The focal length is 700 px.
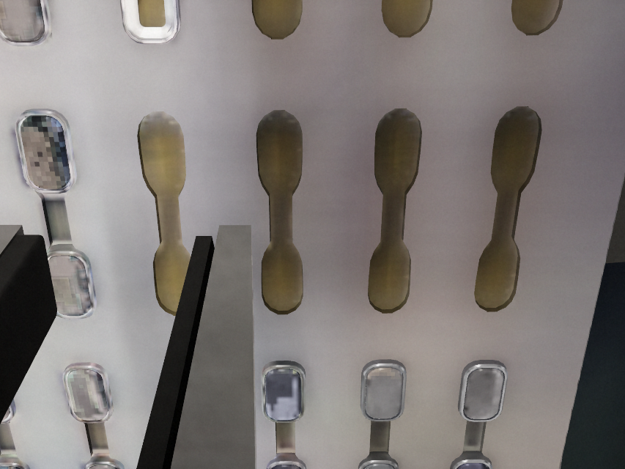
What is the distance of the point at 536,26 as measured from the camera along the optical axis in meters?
0.115

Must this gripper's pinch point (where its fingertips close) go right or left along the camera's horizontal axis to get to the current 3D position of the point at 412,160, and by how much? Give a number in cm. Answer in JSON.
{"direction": "right", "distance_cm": 4.2}

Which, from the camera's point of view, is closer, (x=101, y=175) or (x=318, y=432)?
(x=101, y=175)

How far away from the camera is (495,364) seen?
14.3cm

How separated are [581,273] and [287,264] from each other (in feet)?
0.183

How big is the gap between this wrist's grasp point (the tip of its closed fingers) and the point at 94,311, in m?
0.050

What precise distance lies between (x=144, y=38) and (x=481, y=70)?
55 millimetres

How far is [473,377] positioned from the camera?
14.4 centimetres

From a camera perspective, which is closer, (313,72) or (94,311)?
(313,72)

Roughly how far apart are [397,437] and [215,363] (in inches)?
3.86

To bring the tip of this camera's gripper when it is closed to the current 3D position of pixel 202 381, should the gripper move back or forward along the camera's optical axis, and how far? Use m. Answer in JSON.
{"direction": "back", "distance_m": 0.029}

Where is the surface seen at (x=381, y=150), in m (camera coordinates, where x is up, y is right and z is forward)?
(0.015, 0.012, 0.124)

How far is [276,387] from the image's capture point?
0.144 m

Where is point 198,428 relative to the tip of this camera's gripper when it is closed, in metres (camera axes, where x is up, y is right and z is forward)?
(-0.011, 0.015, -0.034)

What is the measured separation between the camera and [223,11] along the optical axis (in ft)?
0.364

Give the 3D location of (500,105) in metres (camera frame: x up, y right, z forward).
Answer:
(0.022, 0.032, 0.119)

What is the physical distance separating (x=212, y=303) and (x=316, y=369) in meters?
0.075

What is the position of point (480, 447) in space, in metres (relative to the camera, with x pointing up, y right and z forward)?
(-0.047, 0.037, 0.156)

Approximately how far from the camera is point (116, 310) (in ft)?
0.447

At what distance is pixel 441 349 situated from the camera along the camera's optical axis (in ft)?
0.467

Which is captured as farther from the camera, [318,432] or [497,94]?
[318,432]

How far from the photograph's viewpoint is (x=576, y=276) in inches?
5.32

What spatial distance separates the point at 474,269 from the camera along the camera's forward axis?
13.4 cm

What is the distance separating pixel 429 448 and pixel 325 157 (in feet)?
0.236

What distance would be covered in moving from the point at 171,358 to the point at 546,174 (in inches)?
3.29
